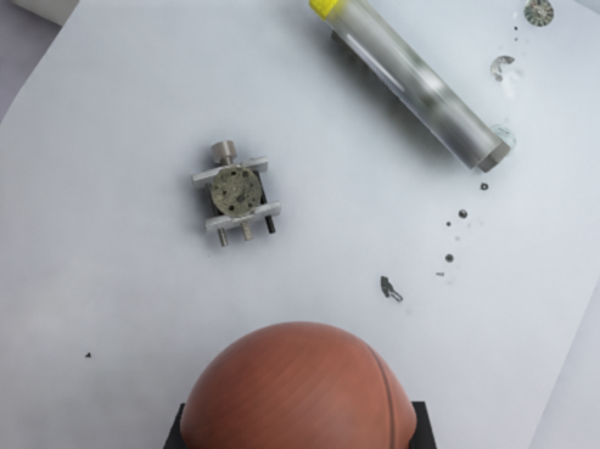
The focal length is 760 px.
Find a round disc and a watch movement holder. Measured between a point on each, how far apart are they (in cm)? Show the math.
Round disc: pixel (536, 11), depth ≈ 28.8 cm
Watch movement holder: pixel (236, 190), depth ≈ 25.0 cm
Gap across the image ≈ 13.0 cm
Depth gap = 28.8 - 25.0 = 3.8 cm
Straight-line distance = √(gap across the image² + depth gap²) = √(13.0² + 3.8²) = 13.5 cm
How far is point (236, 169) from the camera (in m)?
0.251
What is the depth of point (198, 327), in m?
0.255
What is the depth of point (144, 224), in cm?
25.8
